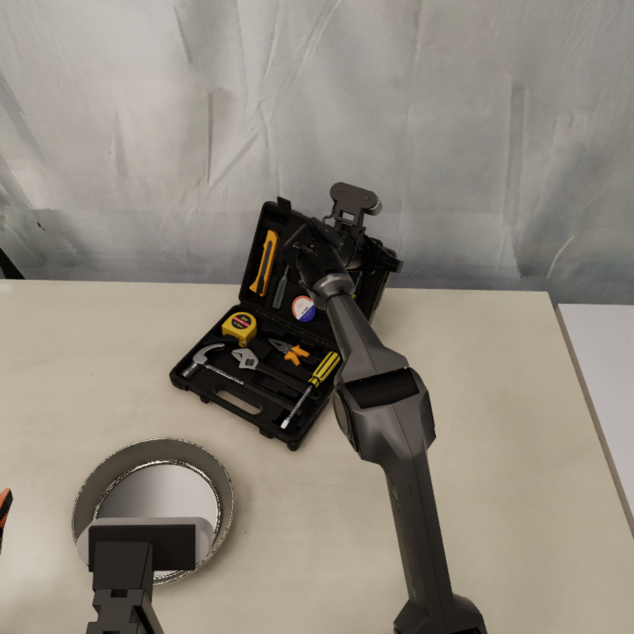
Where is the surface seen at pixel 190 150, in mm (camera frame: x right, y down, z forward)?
(-232, -305, 1177)

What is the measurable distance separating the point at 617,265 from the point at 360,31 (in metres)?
0.787

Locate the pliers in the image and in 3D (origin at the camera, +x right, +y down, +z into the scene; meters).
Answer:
(286, 352), at (-0.055, 0.064, 1.179)

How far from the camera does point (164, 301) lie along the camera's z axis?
128.0 cm

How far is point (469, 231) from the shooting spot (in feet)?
4.336

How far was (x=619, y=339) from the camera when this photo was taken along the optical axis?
1237 mm

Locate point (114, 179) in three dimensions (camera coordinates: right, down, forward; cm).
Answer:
(-38.8, -26.3, 123.0)

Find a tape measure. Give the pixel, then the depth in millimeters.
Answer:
[243,321], 1205 millimeters

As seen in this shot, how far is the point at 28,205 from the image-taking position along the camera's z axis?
126.7 cm

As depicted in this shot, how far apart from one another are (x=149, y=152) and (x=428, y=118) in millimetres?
508

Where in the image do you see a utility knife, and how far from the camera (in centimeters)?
[261, 288], 121.7 centimeters

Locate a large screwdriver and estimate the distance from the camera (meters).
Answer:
[324, 368], 1.125 meters

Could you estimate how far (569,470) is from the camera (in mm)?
1056

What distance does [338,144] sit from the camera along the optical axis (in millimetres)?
1166

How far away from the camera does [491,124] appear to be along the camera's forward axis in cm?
113.6

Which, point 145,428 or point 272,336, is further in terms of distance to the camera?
point 272,336

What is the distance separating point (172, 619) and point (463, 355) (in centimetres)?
67.4

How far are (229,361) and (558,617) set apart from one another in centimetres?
65.9

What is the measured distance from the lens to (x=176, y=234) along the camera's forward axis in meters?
1.322

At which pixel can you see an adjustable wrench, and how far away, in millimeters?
(252, 363), 1156 millimeters

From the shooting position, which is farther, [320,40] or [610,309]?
[610,309]
